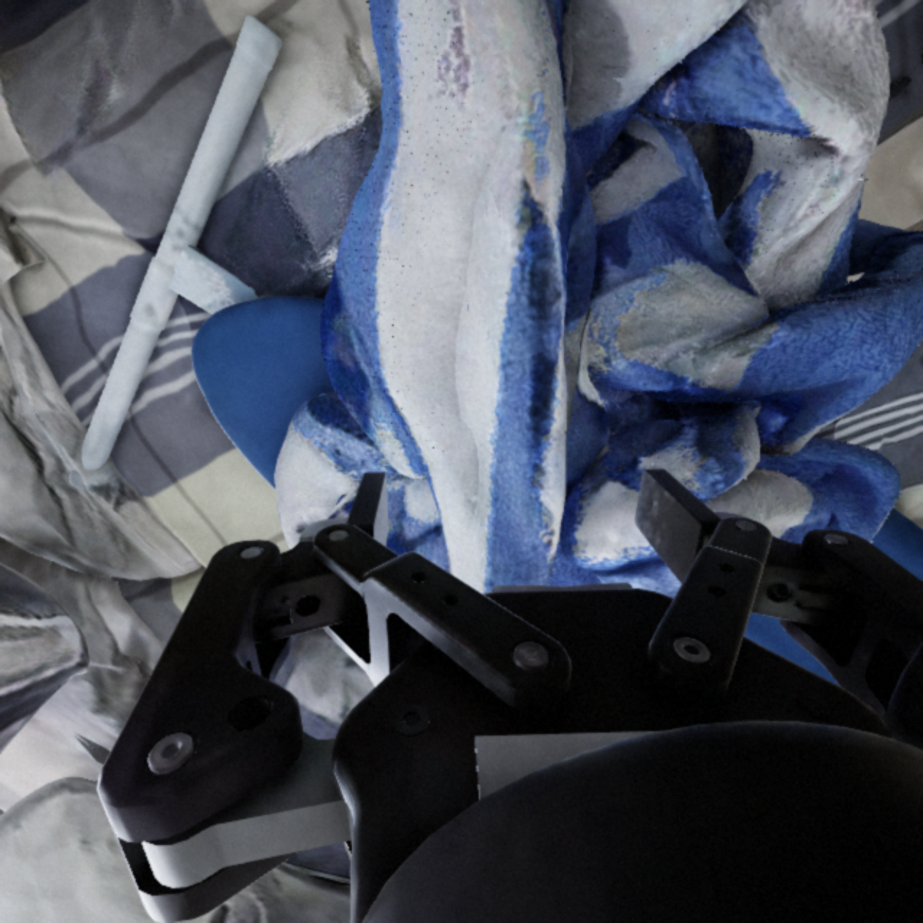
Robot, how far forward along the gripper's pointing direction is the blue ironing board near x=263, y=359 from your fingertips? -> ~179 millimetres.
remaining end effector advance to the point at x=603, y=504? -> ~52 millimetres.
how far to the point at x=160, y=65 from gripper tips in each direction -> Left 190 millimetres, up 186 millimetres, forward 215 millimetres.
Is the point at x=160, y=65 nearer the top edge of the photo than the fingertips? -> Yes.
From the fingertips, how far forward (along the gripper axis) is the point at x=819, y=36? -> ~63 millimetres.
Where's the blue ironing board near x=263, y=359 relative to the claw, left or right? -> Left.
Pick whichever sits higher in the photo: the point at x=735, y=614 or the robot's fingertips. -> The robot's fingertips.
